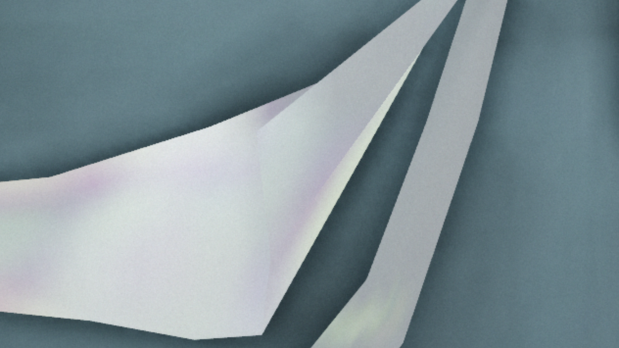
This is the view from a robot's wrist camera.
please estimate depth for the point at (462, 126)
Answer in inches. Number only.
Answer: 3.0
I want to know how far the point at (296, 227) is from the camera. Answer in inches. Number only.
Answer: 3.0
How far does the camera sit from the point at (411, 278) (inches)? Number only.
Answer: 3.0
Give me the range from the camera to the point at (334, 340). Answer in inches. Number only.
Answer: 3.2
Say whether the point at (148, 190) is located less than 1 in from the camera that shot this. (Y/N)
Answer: N.
